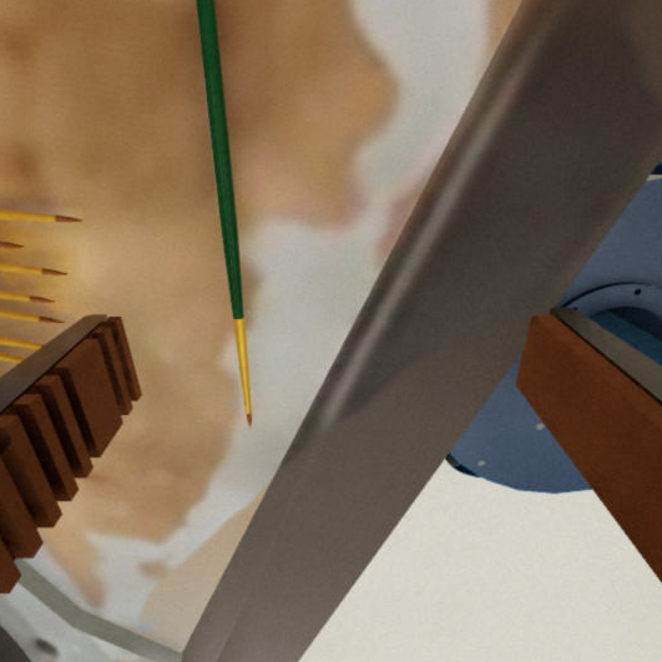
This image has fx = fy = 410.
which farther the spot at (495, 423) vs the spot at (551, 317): spot at (495, 423)
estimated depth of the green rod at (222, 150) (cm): 9.5
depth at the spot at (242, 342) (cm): 11.4
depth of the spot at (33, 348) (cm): 11.2
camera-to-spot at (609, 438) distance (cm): 5.1
